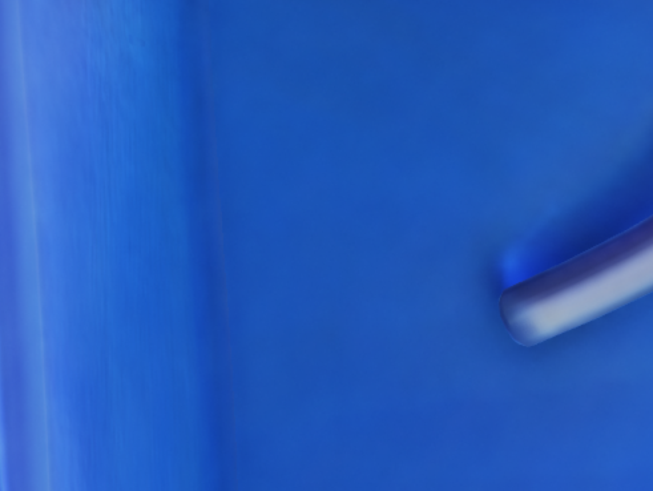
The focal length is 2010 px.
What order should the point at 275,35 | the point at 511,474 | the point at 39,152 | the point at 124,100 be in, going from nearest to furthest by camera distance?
the point at 39,152, the point at 124,100, the point at 511,474, the point at 275,35

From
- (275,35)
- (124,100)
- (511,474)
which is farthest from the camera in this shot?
(275,35)

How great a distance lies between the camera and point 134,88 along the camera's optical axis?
73.1cm

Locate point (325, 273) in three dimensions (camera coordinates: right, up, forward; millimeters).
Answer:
(-1, -11, 784)

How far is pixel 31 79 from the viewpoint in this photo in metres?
0.615

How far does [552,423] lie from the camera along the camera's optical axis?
759 millimetres

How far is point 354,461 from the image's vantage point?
766 mm

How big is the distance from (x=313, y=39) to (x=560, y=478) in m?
0.202

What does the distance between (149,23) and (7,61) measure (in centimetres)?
16.2

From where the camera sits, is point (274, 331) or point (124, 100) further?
point (274, 331)

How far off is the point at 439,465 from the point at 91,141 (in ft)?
0.649

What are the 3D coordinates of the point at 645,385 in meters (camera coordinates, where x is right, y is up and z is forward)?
(0.121, -0.053, 0.758)

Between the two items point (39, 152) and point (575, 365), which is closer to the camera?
point (39, 152)

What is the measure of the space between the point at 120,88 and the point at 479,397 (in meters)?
0.182

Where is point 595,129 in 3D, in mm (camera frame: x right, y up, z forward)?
(105, 45, 783)

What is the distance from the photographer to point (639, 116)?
781 mm

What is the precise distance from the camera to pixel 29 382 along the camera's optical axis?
1.946 ft

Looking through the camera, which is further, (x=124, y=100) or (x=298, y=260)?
(x=298, y=260)

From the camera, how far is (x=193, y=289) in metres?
0.775

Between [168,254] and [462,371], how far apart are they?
123mm

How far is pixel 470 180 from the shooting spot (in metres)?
0.785

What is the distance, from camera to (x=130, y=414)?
666mm

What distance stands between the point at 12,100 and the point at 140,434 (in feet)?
0.418
